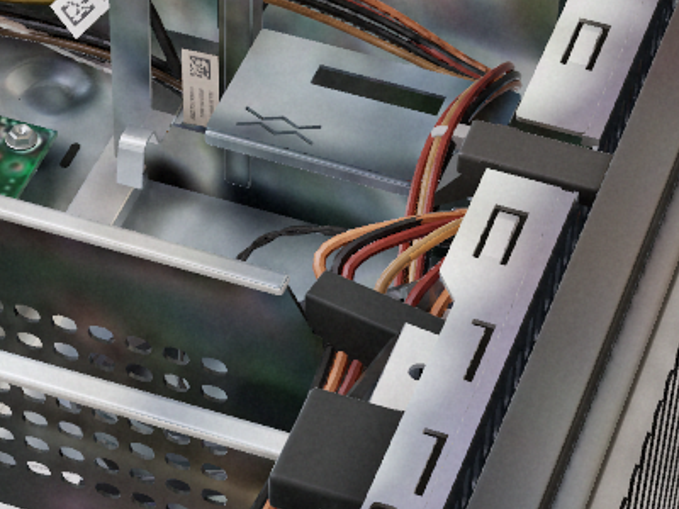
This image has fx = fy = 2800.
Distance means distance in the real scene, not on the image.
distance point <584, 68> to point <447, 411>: 8 centimeters
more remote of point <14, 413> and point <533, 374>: Point <14, 413>
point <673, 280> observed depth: 41 centimeters
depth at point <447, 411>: 39 centimeters
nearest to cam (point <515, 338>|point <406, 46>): Point <515, 338>
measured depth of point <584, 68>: 45 centimeters
